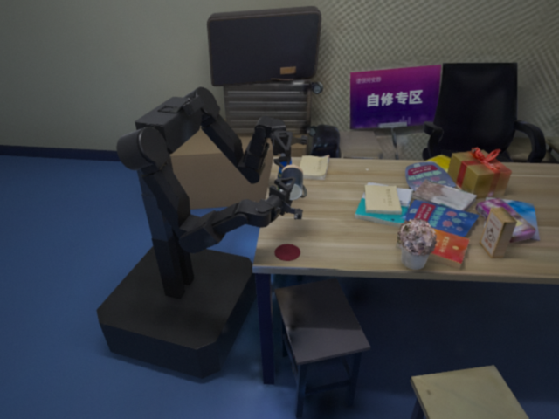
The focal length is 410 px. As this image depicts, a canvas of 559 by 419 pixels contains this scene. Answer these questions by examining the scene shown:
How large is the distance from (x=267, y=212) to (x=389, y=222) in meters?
0.545

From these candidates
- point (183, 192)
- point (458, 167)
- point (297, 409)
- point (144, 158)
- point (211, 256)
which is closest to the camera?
point (144, 158)

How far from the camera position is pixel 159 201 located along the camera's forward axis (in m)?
1.385

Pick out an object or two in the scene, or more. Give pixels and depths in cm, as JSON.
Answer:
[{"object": "pink flowers", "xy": [422, 242], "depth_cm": 129.0}, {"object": "blue rectangular packet", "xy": [457, 219], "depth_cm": 156.7}, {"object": "stool", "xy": [333, 331], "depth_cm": 155.3}, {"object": "gold gift box", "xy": [492, 183], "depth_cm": 170.5}, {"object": "black mug", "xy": [295, 194], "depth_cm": 145.3}]

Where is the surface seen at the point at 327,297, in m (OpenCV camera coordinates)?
(0.199, 0.366, 1.696)

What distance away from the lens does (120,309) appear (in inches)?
74.05

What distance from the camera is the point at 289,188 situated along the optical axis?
133.6 cm

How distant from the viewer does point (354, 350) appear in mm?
1482

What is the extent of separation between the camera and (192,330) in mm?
1777

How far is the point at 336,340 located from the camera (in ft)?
4.985

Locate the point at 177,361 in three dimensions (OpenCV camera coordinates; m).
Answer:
(-0.450, 0.674, 1.797)

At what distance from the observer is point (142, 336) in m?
1.768

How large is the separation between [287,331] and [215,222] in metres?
0.524

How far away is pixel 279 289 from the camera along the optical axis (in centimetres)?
173.7

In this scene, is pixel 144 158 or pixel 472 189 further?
pixel 472 189

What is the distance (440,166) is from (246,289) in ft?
3.672

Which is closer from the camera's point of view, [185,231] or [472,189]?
[185,231]

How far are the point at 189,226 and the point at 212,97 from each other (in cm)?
55.0
